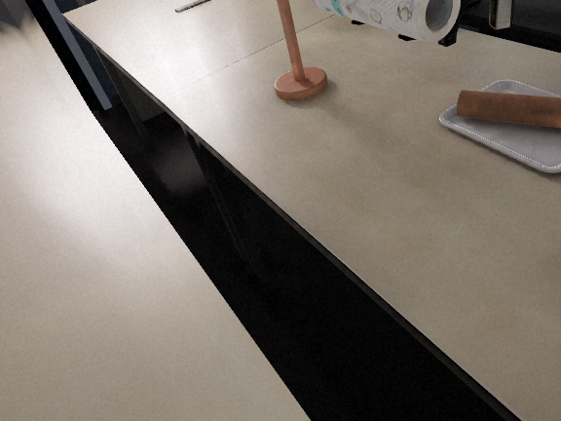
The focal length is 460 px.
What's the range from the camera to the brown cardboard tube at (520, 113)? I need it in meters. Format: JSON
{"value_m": 0.77}

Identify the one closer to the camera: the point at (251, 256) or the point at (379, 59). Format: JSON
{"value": "point at (379, 59)"}

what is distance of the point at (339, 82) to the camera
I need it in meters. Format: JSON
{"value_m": 1.08}

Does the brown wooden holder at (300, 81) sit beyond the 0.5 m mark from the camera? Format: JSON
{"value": true}

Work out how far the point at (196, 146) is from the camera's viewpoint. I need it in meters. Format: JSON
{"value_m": 1.43}

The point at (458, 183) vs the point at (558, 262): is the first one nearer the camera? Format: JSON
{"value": false}

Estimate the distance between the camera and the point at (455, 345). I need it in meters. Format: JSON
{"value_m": 0.53}

